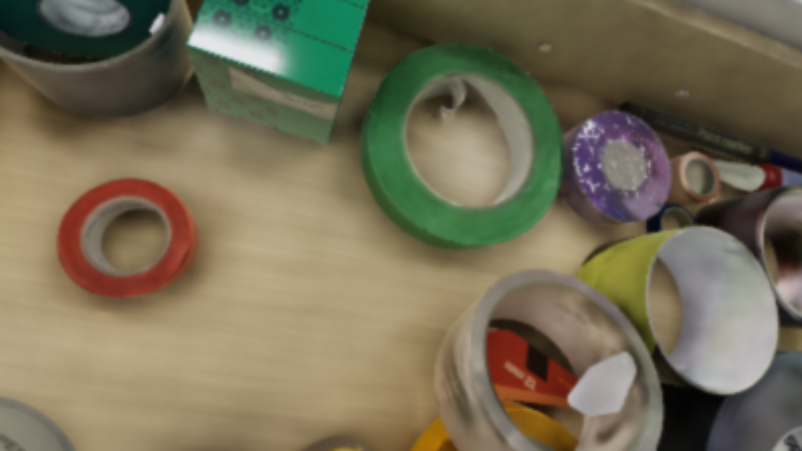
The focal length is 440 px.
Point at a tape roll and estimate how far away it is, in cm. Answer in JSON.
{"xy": [736, 336], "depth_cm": 25.1}
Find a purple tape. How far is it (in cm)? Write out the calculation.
Pixel: (627, 162)
Opposite edges: (616, 111), (616, 226)
Size in pixels = 226 - 111 = 115 px
Actual size ≈ 7.4 cm
Distance from the camera = focal length × actual size / size in pixels = 440 × 7.4 / 115 = 28.3 cm
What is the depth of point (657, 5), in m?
0.224
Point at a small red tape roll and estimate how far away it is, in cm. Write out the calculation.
Pixel: (87, 229)
Opposite edges: (127, 178), (127, 296)
Size in pixels = 296 - 178 = 118 px
Actual size ≈ 5.3 cm
Distance from the camera = focal length × actual size / size in pixels = 440 × 5.3 / 118 = 19.8 cm
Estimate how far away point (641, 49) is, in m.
0.253
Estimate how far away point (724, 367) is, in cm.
24.3
